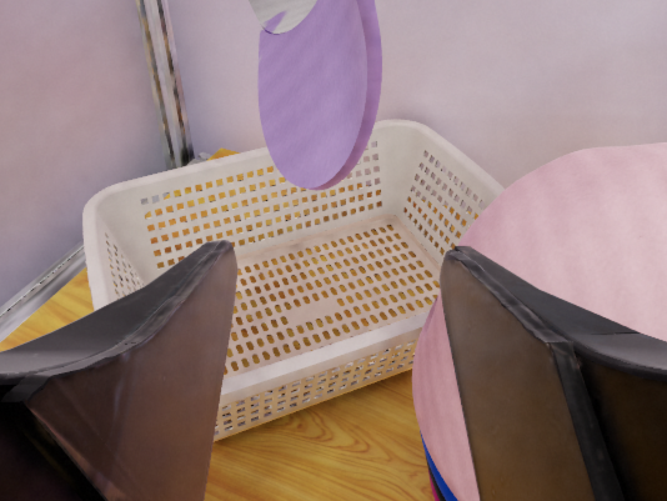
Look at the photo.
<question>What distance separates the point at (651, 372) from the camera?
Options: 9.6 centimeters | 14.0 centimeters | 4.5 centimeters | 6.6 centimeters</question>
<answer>6.6 centimeters</answer>
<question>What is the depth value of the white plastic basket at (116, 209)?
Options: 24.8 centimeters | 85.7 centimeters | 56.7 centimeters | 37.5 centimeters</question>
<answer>56.7 centimeters</answer>
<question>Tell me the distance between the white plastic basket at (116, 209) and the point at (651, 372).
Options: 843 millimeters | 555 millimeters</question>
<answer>555 millimeters</answer>
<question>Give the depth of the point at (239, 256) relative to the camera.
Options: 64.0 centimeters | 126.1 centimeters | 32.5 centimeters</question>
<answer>64.0 centimeters</answer>
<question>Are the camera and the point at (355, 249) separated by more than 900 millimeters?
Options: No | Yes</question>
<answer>No</answer>
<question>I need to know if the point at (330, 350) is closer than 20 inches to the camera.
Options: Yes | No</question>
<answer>Yes</answer>
